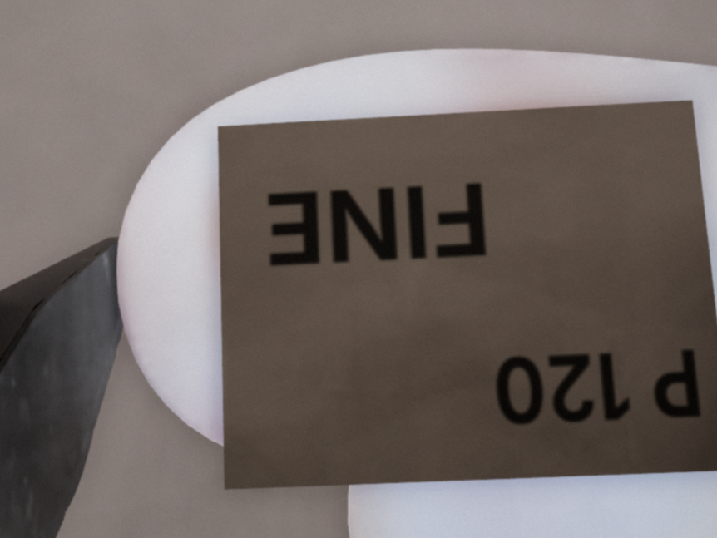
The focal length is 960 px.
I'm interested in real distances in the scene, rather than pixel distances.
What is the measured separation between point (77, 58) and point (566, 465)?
127mm

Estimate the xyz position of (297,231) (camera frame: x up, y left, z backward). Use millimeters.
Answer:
(5, 7, -116)

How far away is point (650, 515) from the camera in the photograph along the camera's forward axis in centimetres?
11.2

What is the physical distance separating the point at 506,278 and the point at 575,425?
1.9 centimetres

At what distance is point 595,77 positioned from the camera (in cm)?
12.1

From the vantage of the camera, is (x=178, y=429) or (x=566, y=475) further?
(x=178, y=429)

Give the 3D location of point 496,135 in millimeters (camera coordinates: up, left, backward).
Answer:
(16, -17, -117)

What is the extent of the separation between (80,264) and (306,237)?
27mm

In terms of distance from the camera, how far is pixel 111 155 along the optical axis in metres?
0.18

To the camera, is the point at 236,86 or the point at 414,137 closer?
the point at 414,137

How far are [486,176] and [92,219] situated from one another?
92 millimetres

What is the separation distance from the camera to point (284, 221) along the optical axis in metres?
0.12

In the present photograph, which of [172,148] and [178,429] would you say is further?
[178,429]

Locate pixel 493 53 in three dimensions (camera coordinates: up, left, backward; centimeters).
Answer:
(2.7, -1.7, -12.2)

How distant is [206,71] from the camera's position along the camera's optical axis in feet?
0.61

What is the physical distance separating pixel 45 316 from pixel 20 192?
98 millimetres

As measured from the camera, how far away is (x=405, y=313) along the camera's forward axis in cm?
11.3

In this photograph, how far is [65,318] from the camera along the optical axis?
9.8 cm

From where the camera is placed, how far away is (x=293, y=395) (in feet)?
0.37

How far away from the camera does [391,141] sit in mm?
117

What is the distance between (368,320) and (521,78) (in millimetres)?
37
